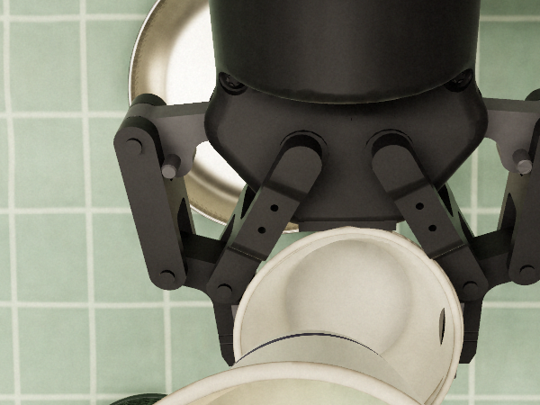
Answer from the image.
Need the closer of pixel 249,229 and pixel 493,352 to the camera. Answer in JSON.

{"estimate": "pixel 249,229"}

How far does pixel 257,17 lie from the point of view of this shot (centimeters)? Round it. Answer in JSON.

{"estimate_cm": 20}

For this image, is pixel 63,265 less than 20 cm away from the camera? Answer in JSON.

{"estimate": false}

When you look at this photo, can you tell me which of the two, pixel 261,226 or pixel 201,184, is positioned farther away from the camera that took it? Answer in JSON.

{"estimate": "pixel 201,184"}

Estimate, in the real 3D scene, the distance from pixel 493,352 to pixel 261,226. Answer in centimeters. Round it. Answer in JSON.

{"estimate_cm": 20}

